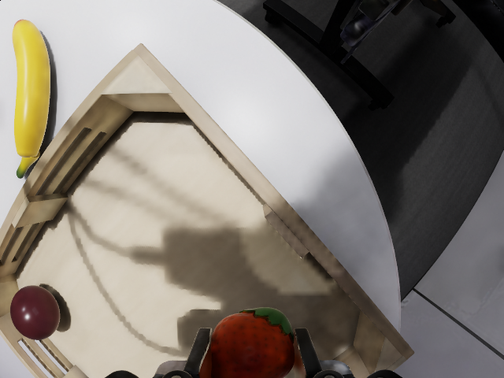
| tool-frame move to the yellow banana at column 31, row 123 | Left: 0.185m, up: 0.133m and forward: 0.043m. |
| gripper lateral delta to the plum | Left: 0.190m. |
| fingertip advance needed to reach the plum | 0.034m. |
